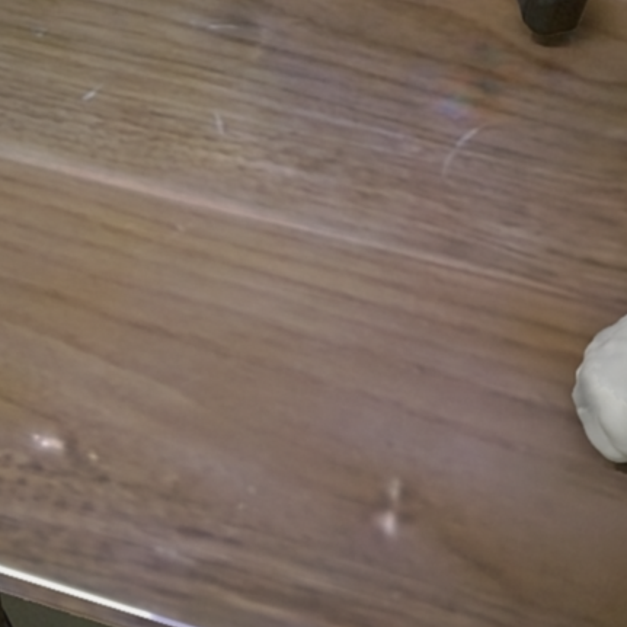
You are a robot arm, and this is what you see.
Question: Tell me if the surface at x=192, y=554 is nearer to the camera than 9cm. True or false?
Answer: False.

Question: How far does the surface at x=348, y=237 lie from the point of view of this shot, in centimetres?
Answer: Approx. 22.0cm.

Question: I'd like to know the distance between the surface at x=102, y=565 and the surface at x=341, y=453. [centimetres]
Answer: Approx. 6.1cm.

